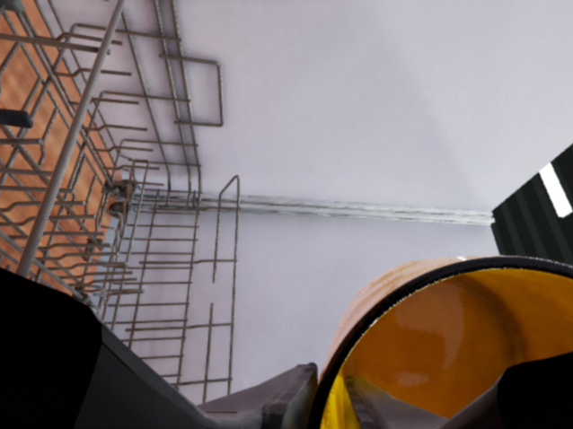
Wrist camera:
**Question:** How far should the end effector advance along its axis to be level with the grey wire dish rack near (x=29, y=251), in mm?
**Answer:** 63 millimetres.

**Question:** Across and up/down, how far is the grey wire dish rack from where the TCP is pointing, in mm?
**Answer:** Left: 140 millimetres, up: 3 millimetres.

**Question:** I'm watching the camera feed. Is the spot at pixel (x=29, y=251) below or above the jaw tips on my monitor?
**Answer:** Above.

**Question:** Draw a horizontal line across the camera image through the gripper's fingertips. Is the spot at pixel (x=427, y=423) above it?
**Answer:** No.

